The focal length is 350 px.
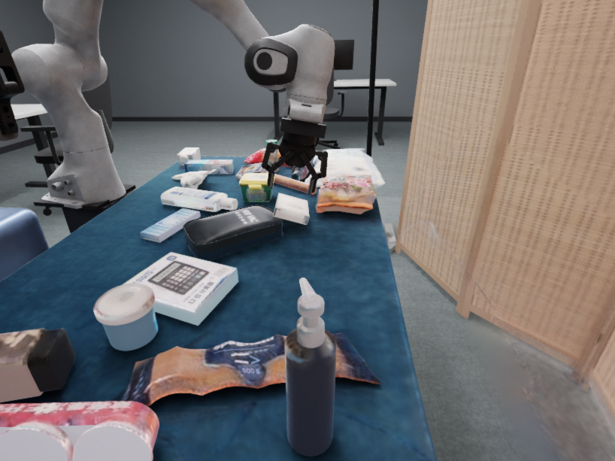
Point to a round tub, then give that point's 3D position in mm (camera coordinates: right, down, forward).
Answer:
[119,336], at (-250, 140, 450)

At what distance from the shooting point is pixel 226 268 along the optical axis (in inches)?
23.48

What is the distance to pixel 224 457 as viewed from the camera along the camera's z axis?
34.8 cm

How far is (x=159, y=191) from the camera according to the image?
101.3 centimetres

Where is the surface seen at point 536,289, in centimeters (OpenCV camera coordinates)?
(84.7, 21.8, 136.5)

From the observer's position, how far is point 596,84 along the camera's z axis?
106.7 cm

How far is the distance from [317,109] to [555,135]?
91.9 centimetres

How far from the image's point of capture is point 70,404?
335 mm

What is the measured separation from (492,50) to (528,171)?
0.45 meters

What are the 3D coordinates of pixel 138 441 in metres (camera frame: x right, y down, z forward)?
(-0.152, 0.189, 0.307)

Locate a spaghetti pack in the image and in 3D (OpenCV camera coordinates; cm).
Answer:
(189,375), at (-14.1, 17.2, 40.8)

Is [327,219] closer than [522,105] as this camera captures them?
Yes

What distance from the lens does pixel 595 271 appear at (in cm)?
120.3

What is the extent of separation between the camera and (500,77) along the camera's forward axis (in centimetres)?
127.5

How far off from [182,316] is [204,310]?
0.03m

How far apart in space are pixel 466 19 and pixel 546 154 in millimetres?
614

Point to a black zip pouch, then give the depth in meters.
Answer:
(230, 233), 0.688 meters

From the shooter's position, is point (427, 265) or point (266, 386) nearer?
point (266, 386)

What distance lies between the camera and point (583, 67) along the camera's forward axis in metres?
1.08

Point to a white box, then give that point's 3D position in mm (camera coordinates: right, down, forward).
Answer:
(291, 210), at (-37, -42, 747)

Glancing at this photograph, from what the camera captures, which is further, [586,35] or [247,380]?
[586,35]
